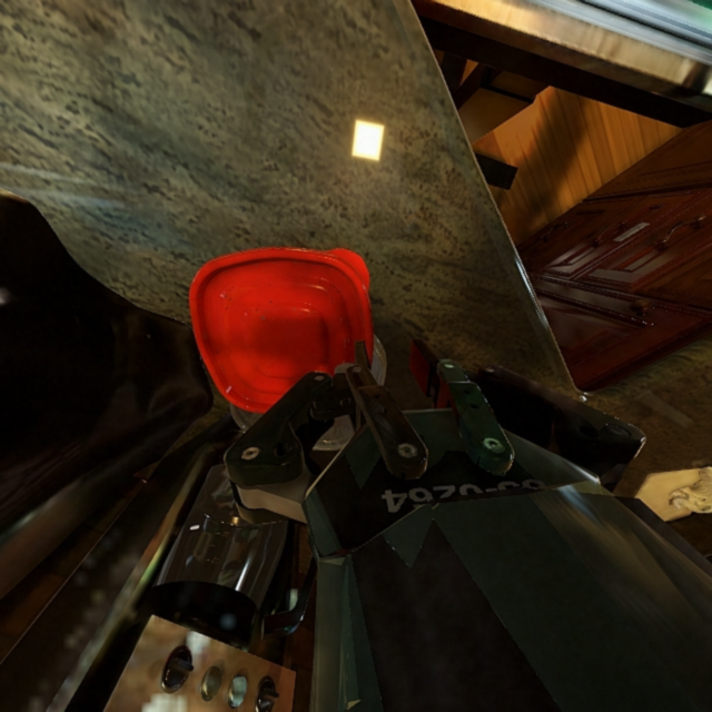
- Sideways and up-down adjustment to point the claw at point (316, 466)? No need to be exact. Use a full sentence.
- Lining up the fingers on point (316, 466) means moving them 8 cm left and 27 cm down.
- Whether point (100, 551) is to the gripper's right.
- nope
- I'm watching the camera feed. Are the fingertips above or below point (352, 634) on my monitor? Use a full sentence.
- In the image, the fingertips are above point (352, 634).
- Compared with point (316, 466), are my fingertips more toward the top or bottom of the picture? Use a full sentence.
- The fingertips are closer to the top edge than point (316, 466).
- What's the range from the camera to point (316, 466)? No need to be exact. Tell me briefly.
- Point (316, 466) sits 42 cm from the camera.
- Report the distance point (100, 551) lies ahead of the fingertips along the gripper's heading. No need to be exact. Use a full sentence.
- Counting only the direction the gripper points, point (100, 551) is ahead of the jaw tips by 2 cm.
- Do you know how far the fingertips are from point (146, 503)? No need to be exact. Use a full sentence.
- The gap from the gripper tips to point (146, 503) is around 35 cm.
